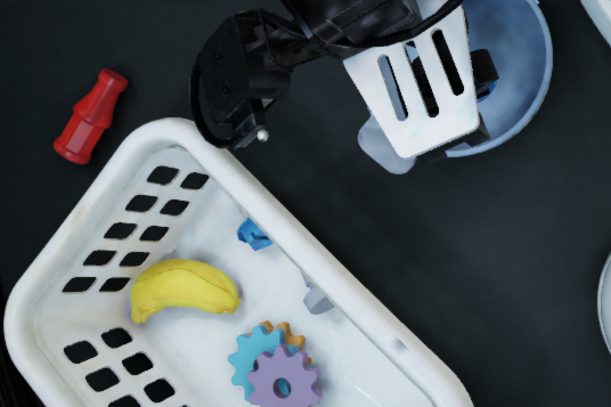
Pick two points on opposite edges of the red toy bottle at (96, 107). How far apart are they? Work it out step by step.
Real span ≈ 7.8 cm
Edge pixels: (66, 159), (117, 73)
Apparent span = sqrt((117 - 66)^2 + (159 - 73)^2) = 100 px
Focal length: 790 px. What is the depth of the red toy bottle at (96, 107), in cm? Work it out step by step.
Distance from the camera = focal length * real span / apparent span = 790 * 7.8 / 100 = 61.6 cm
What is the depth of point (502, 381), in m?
0.50
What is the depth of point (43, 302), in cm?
53.0
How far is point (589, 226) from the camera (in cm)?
49.3
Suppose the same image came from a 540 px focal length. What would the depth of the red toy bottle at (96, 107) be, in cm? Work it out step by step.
Distance from the camera = focal length * real span / apparent span = 540 * 7.8 / 100 = 42.1 cm
